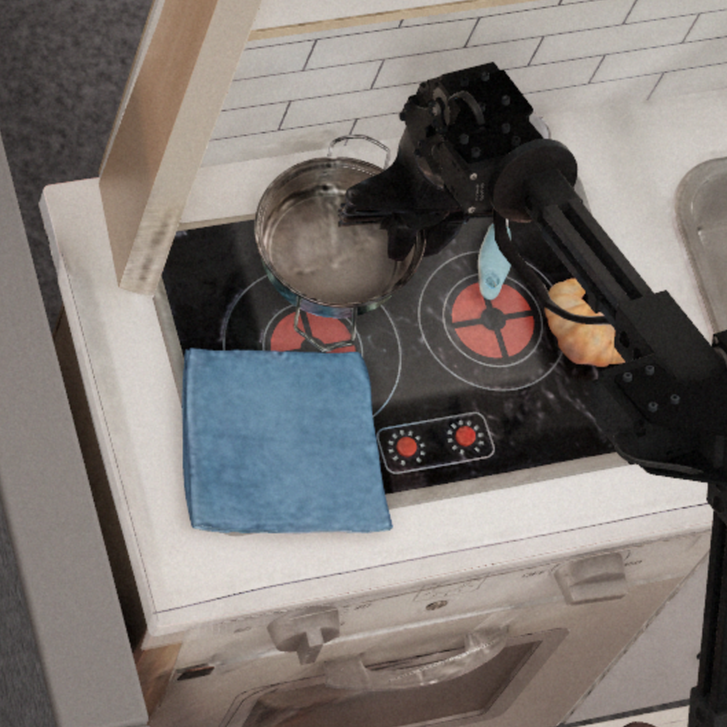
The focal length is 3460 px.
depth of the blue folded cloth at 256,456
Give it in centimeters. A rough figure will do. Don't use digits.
one hundred ninety-nine centimetres
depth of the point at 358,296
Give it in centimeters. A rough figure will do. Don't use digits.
two hundred two centimetres
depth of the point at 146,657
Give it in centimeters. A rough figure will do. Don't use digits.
two hundred three centimetres
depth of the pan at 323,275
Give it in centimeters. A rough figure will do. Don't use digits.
two hundred two centimetres
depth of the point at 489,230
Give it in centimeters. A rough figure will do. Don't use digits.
two hundred eight centimetres
